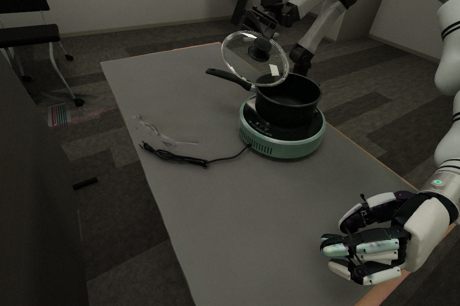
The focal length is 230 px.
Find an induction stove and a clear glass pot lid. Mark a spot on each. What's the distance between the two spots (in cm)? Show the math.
Induction stove: pixel (275, 147), depth ≈ 62.0 cm
Clear glass pot lid: pixel (260, 59), depth ≈ 60.5 cm
Gap across the image ≈ 23.0 cm
Depth gap = 62.0 - 60.5 = 1.5 cm
Total distance = √(gap across the image² + depth gap²) = √(23.0² + 1.5²) = 23.0 cm
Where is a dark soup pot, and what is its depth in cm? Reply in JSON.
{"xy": [285, 108], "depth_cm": 60.6}
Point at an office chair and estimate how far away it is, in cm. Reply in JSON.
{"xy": [78, 103], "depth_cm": 201.4}
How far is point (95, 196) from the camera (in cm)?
139.3
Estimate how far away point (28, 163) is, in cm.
91.7
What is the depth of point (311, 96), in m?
0.718
